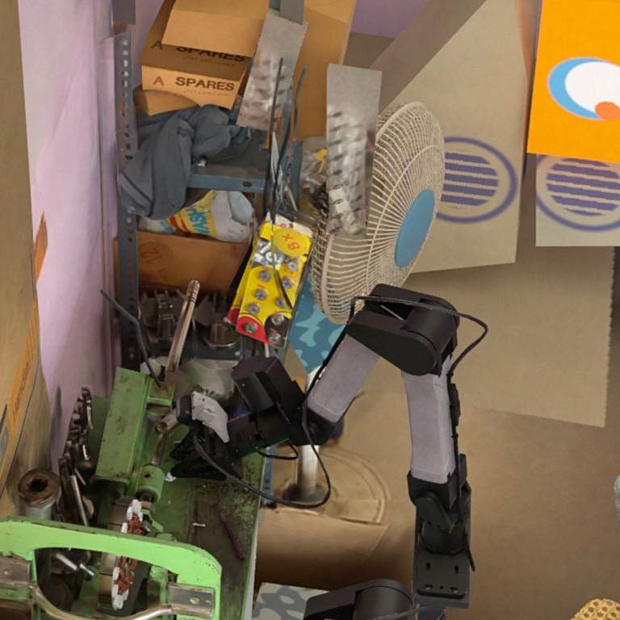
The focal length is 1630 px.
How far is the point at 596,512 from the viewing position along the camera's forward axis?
3440mm

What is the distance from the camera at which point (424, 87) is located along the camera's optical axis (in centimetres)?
351.4

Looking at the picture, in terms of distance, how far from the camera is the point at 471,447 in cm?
356.2

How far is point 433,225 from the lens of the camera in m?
3.769

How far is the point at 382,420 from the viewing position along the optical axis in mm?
3610

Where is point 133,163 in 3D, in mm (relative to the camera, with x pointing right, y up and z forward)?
(-287, 238, 2649)

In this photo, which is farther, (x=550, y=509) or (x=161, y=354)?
(x=550, y=509)

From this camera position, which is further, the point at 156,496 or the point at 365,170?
the point at 365,170

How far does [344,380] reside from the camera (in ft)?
7.213

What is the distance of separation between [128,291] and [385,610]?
48.63 inches

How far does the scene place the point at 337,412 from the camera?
2.236m

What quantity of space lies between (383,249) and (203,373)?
0.520m

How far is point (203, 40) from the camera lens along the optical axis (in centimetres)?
253.7

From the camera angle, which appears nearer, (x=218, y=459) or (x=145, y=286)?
(x=218, y=459)

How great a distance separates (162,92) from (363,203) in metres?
0.376

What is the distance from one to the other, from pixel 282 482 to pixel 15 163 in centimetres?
159.3

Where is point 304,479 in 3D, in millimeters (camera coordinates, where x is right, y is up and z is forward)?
(-11, -351, 3359)
